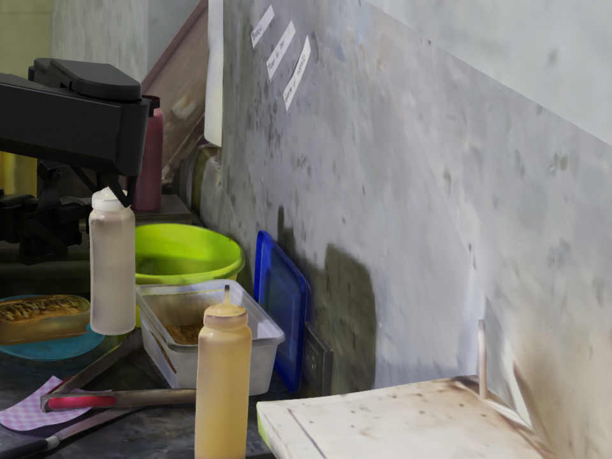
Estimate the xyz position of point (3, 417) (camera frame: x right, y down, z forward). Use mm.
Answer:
(-420, 262, 2315)

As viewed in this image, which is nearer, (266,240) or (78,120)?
(78,120)

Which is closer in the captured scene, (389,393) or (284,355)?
(389,393)

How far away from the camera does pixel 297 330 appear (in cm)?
244.0

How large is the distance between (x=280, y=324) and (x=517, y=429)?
35.68 inches

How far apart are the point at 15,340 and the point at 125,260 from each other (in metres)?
0.326

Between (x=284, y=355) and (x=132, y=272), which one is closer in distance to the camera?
(x=132, y=272)

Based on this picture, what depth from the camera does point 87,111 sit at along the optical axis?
1.922 metres

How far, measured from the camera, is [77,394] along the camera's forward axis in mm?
2361

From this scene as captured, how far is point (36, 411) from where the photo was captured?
235.7cm

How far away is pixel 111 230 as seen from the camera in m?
2.316

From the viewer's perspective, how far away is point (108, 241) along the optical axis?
7.614 feet

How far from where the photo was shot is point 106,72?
200.8cm

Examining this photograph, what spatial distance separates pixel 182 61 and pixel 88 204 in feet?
3.244

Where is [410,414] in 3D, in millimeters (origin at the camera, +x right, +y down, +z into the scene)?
(107, 189, 1706)

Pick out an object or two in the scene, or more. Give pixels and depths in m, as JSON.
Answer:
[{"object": "orange sauce bottle", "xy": [214, 430], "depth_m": 2.153}, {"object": "pink checked sheet", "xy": [17, 413], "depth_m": 2.340}, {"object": "hot dog bun", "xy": [47, 312], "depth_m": 2.586}, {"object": "white squeeze bottle", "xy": [115, 310], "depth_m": 2.354}, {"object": "knife", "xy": [63, 435], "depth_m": 2.275}]

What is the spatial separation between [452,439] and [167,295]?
1.019m

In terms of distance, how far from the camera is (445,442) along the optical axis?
1.646 meters
